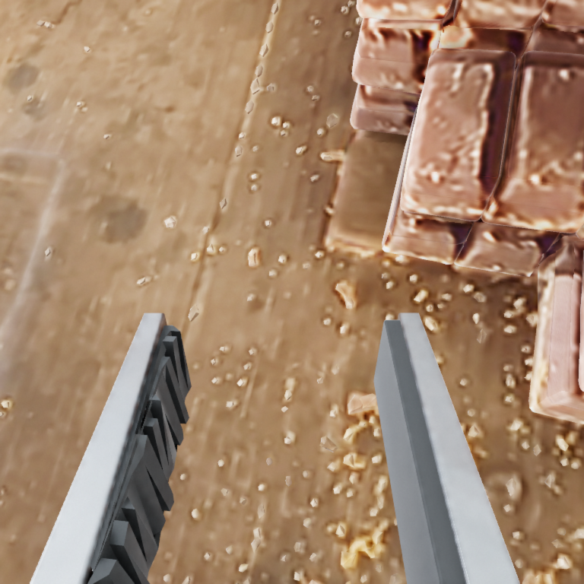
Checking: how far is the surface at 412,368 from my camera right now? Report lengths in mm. 83 millimetres.
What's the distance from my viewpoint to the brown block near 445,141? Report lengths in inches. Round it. 6 inches.
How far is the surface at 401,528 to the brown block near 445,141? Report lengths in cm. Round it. 12 centimetres.
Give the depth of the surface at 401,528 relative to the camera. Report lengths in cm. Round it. 8 centimetres.
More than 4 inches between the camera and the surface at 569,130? Yes.
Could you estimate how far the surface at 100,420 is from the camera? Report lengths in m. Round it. 0.07 metres.
